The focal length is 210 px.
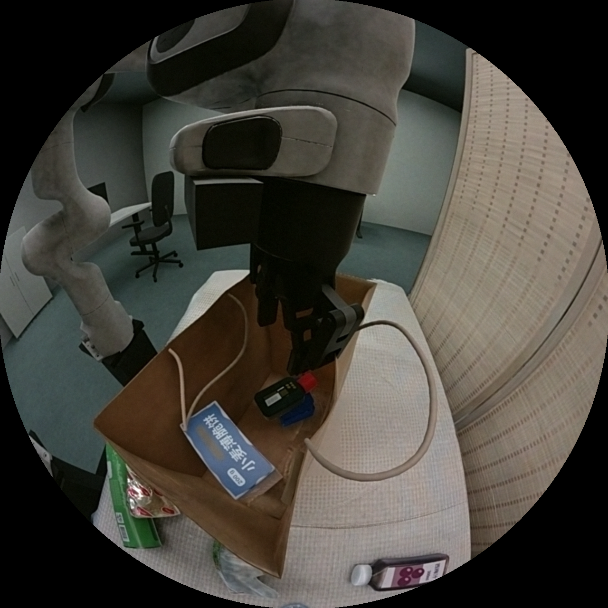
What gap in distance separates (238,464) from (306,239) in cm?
18.8

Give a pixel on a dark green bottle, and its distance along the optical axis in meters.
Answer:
(290, 393), 0.313 meters

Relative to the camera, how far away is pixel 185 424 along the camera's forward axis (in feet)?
0.430

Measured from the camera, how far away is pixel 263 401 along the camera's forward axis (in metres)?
0.303

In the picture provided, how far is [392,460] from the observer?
0.965 ft

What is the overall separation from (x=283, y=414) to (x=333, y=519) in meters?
0.214

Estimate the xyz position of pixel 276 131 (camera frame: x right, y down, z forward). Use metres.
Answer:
(-0.011, -0.068, 0.064)

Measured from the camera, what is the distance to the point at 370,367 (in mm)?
468

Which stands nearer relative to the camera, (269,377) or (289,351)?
(289,351)

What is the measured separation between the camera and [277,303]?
232mm

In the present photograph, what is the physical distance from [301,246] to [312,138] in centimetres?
5.9

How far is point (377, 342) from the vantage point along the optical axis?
1.748 ft

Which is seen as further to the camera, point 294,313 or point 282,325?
point 282,325

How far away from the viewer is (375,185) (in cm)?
9.9

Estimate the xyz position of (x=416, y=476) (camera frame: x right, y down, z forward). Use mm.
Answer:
(212, 324, 261)

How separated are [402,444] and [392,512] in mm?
143

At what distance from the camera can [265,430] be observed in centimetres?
33.8

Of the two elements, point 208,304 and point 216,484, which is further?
point 208,304
